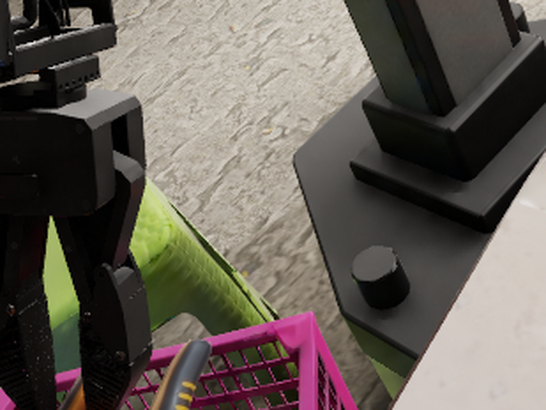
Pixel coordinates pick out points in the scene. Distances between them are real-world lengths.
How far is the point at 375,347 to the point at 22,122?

Estimated: 697 mm.

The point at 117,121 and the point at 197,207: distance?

It comes to 1376 mm.

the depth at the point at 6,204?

Looks like 438 mm.

